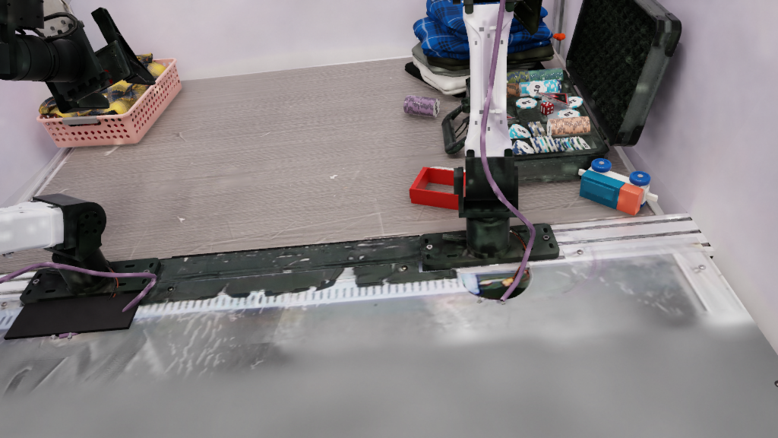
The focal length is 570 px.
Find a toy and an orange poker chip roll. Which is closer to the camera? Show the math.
Toy: at (617, 186), depth ≈ 87.6 cm
Orange poker chip roll: at (572, 123), depth ≈ 99.1 cm
Comparison: 87.6 < 99.1
Answer: toy
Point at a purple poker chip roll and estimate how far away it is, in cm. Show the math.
Position in the image: (419, 109)
Endpoints: (403, 103), (439, 108)
Apparent size = √((439 - 403)² + (108 - 103)²) = 36 px
True size ≈ 7.7 cm
Depth = focal length · true size / apparent size = 570 · 7.7 / 36 = 121.9 cm
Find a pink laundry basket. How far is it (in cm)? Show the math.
Position in the image: (121, 138)
Endpoints: (56, 144), (180, 83)
Apparent size = √((180 - 56)² + (144 - 83)²) = 138 px
True size ≈ 32.2 cm
Depth = focal length · true size / apparent size = 570 · 32.2 / 138 = 133.0 cm
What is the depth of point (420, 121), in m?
1.188
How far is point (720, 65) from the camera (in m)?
0.752
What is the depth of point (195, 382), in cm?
71.4
